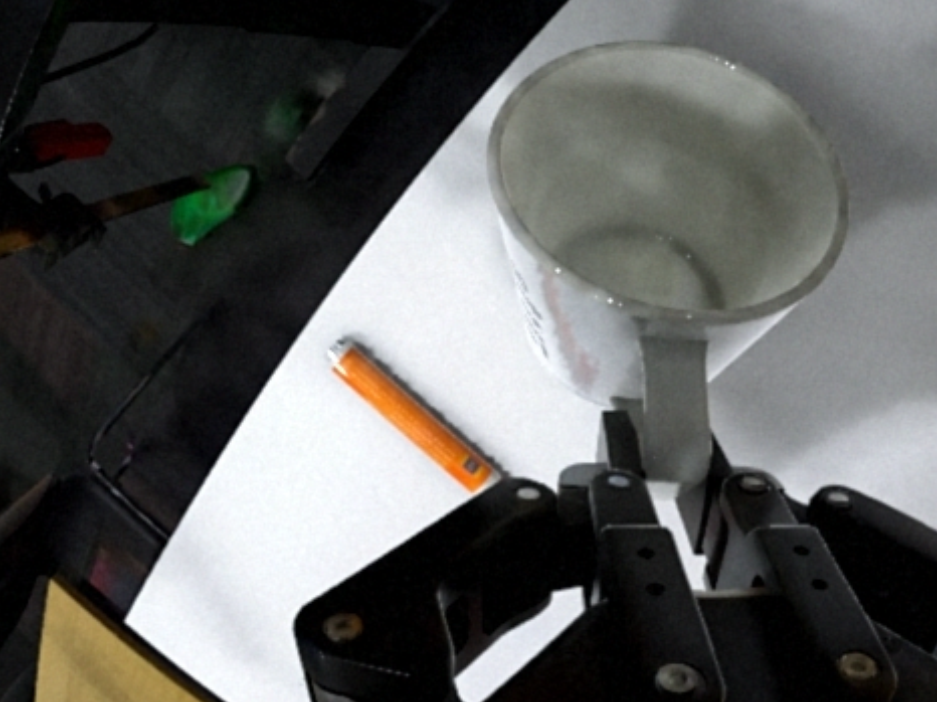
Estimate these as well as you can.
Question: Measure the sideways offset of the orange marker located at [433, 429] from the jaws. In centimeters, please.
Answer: 8.1 to the left

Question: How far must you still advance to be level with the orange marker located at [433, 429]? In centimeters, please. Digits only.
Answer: 11.7

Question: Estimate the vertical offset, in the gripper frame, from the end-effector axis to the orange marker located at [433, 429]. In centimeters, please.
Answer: 5.1 down

